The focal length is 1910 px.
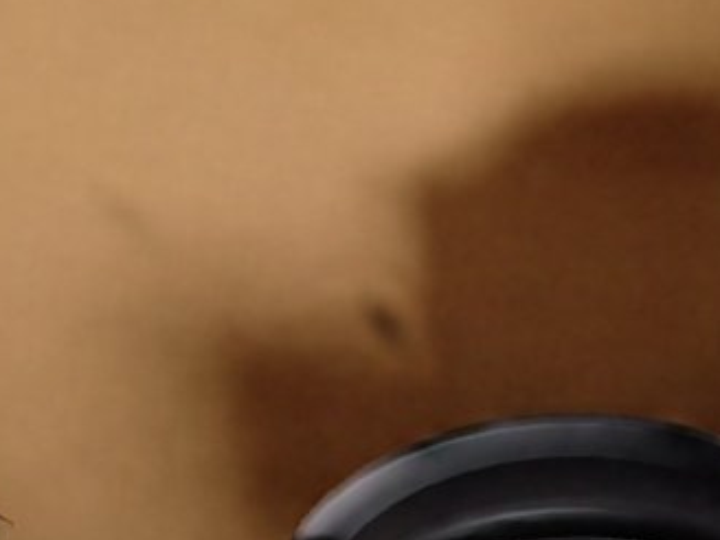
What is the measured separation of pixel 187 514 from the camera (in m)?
0.195

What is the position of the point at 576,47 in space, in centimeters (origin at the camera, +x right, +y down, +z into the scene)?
(1.7, -1.8, 15.3)

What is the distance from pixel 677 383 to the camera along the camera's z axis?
0.580 ft

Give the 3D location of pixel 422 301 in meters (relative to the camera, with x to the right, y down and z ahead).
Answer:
(0.006, 0.003, 0.173)

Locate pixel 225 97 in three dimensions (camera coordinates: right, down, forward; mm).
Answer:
(-11, -14, 160)

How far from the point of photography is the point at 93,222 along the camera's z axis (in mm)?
171

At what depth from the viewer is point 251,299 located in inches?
6.89

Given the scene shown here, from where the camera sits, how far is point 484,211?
0.542 feet

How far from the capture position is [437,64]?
155mm

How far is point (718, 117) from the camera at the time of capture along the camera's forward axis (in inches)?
6.13

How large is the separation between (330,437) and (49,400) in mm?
26

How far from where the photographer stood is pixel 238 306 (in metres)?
0.176

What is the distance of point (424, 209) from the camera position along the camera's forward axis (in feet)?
0.544
